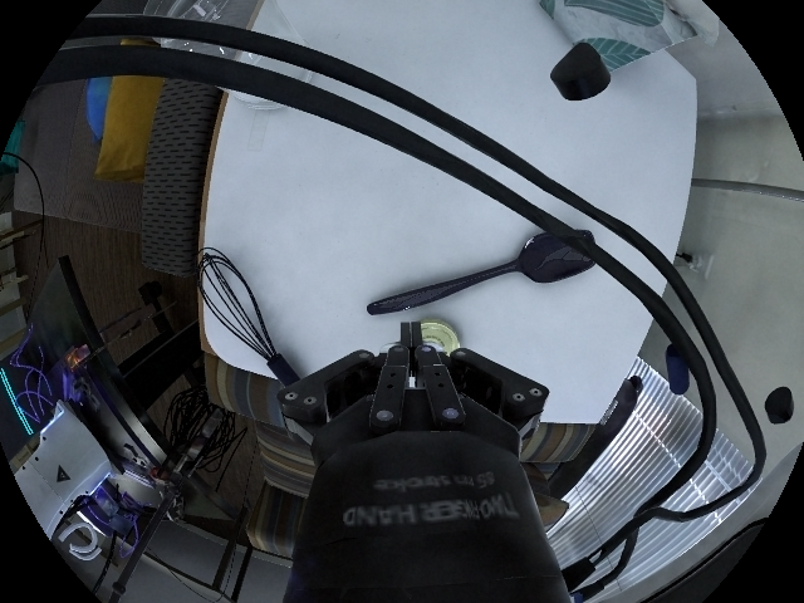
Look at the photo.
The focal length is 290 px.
What lateral offset separates the dark spoon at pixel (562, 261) from the gripper's fingertips? Answer: Right 16.6 cm.
The spot at pixel (377, 23), left of the hand or right of it? Answer: Left.
how much left or right till im lined up with the dark whisk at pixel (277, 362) Answer: Left 14.4 cm.
